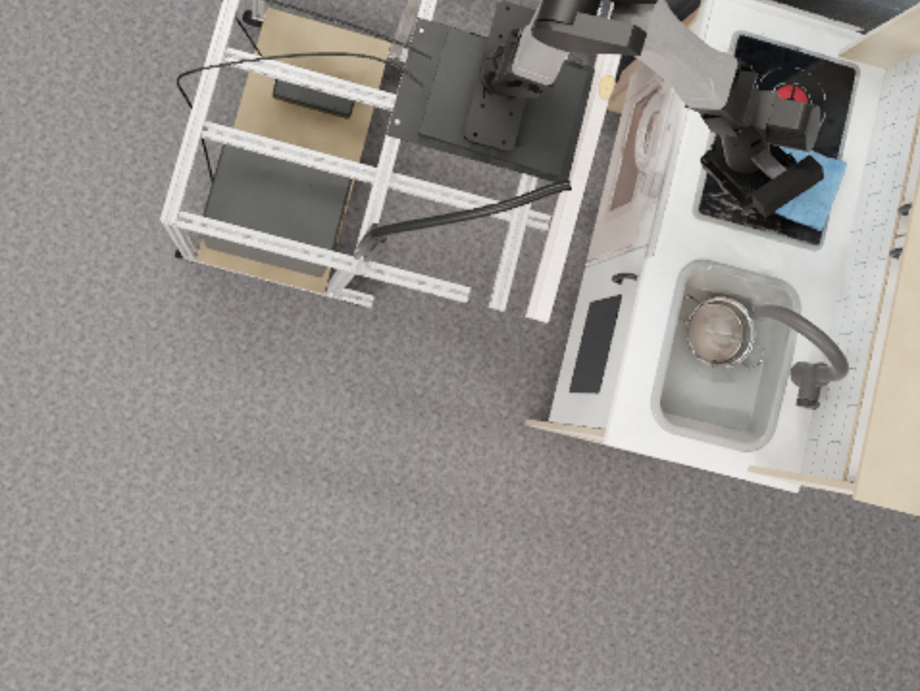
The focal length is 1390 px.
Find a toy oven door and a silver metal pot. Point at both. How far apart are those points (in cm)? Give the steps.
Toy oven door: pixel (620, 222), depth ≈ 215.7 cm
Silver metal pot: pixel (713, 330), depth ≈ 197.8 cm
Offset across the image ≈ 19.3 cm
Depth offset = 215.7 - 197.8 = 17.9 cm
Distance = sqrt(offset across the image^2 + depth offset^2) = sqrt(19.3^2 + 17.9^2) = 26.3 cm
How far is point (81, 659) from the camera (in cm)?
233.5
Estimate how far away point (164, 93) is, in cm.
246.2
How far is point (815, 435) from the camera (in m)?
1.90
